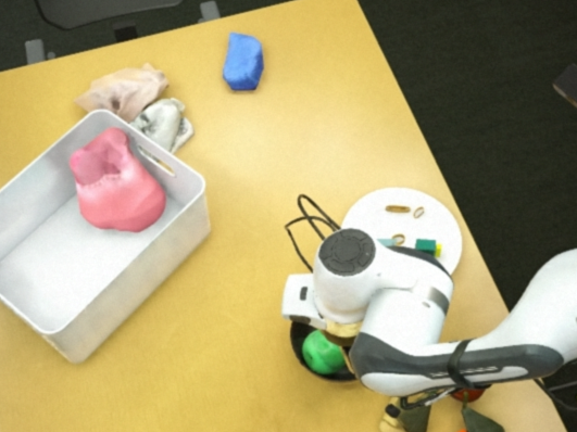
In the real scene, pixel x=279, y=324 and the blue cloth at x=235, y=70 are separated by 1.9 ft, point to point.
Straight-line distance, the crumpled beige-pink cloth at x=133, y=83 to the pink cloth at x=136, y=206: 1.0 ft.
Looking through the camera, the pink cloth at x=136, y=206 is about 4.9 ft away.
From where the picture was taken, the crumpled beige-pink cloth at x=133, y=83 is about 5.4 ft away.
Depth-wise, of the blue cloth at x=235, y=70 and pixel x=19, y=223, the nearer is pixel x=19, y=223.
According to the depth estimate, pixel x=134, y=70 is 5.6 ft from the camera.
